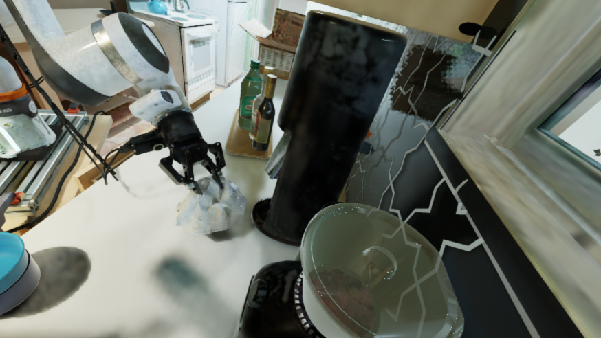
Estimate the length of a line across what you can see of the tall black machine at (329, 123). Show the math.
Physical span ≈ 41.1 cm
Opposite edges: (296, 246), (359, 19)
Span in pixels = √((359 − 296)² + (246 − 19)²) = 236 px
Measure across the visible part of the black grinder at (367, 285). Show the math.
Physical span ≈ 26.0 cm
Opposite edges: (237, 321), (444, 264)
Span in pixels = √((444 − 237)² + (321 − 264)²) = 215 px
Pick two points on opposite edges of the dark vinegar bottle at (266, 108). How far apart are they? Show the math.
Physical span ≈ 21.9 cm
Opposite edges: (258, 150), (271, 83)
Span in pixels = √((271 − 258)² + (150 − 83)²) = 68 px
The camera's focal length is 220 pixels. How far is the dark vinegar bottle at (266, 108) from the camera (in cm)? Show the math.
Depth = focal length × physical span ÷ span in pixels = 220 × 21.9 ÷ 68 = 70.9 cm
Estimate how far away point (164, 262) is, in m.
0.442
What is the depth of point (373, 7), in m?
0.306
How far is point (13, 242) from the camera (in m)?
0.358
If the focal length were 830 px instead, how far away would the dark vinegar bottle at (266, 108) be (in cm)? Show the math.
Depth = focal length × physical span ÷ span in pixels = 830 × 21.9 ÷ 68 = 267.3 cm
